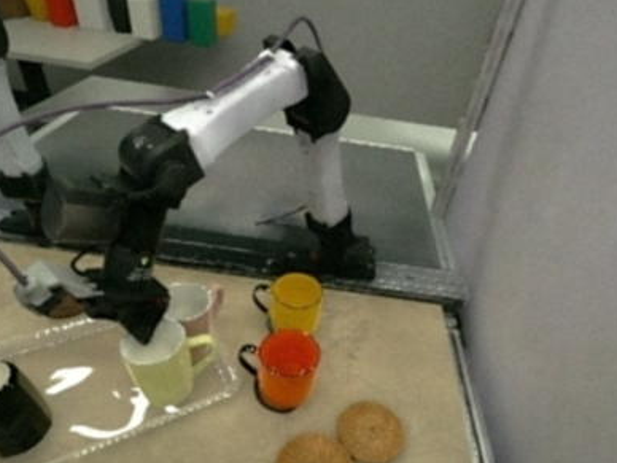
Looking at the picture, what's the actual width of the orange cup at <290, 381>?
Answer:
Around 0.099 metres across.
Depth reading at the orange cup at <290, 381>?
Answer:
0.572 metres or so.
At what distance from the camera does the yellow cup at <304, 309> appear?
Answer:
The depth is 0.673 metres.
